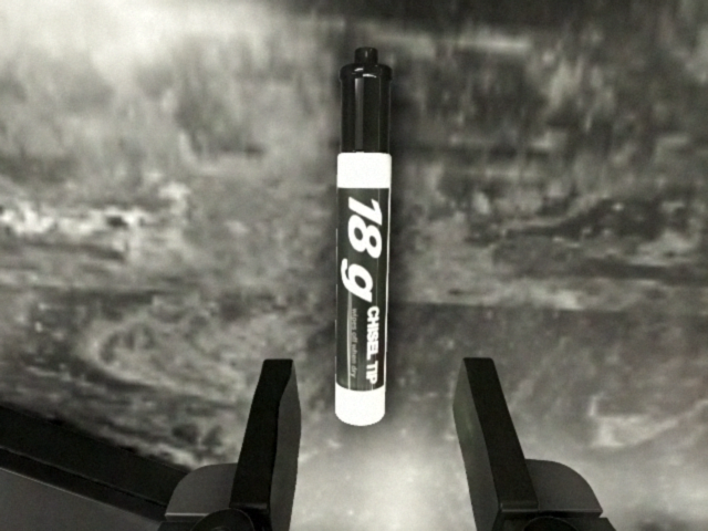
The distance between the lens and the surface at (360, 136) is 0.134 metres.
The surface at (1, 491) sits 0.143 metres from the camera.
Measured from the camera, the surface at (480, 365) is 0.106 metres away.
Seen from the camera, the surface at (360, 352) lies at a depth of 0.146 metres.
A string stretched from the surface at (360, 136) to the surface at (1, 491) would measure 0.163 metres.
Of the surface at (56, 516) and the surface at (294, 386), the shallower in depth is the surface at (294, 386).
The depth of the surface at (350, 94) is 0.133 metres.
